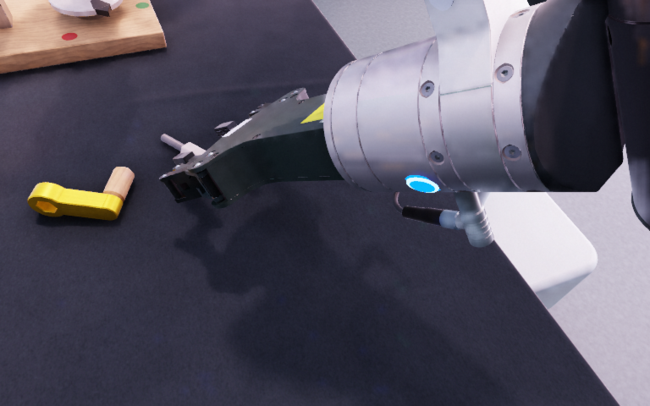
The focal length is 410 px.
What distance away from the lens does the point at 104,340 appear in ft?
0.734

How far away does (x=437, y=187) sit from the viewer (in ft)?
0.463

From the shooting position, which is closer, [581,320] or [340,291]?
[340,291]

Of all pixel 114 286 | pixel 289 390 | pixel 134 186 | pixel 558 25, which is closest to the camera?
pixel 558 25

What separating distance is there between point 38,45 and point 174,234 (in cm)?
23.7

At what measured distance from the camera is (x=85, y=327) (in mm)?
227

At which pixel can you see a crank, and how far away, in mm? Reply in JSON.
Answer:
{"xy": [45, 194], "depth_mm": 254}

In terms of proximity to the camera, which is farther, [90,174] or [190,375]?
[90,174]

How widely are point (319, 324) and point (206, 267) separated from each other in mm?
79

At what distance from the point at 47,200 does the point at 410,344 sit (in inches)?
9.42

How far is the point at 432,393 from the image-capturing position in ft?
0.725

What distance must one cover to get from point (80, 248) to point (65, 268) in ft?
0.050

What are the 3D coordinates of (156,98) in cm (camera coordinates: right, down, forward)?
(-14.6, -9.1, 35.4)

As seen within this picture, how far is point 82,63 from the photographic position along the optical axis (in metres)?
0.377

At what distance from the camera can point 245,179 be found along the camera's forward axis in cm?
21.3

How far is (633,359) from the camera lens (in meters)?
1.020

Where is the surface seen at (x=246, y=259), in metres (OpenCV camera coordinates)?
(-0.051, 0.036, 0.263)

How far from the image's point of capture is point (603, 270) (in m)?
1.181
